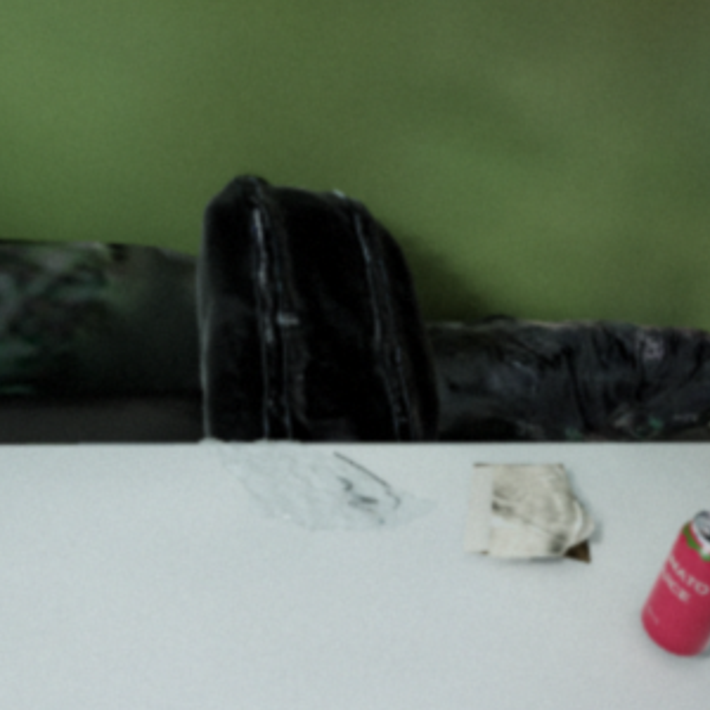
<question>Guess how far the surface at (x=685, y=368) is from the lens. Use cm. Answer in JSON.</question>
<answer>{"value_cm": 116.3}</answer>
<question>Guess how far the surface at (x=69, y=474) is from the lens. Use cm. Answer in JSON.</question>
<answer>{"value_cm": 60.8}</answer>
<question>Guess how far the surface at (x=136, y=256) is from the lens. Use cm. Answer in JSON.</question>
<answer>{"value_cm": 105.2}</answer>
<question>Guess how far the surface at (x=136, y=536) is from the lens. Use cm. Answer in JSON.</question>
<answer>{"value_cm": 53.8}</answer>
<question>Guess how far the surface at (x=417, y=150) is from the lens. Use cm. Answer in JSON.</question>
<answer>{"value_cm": 112.0}</answer>
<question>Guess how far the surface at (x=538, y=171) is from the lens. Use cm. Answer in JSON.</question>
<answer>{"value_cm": 114.6}</answer>
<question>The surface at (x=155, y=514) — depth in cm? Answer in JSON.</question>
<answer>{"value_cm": 56.3}</answer>
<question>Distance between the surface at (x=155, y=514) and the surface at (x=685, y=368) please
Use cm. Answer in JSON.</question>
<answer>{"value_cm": 110.9}</answer>
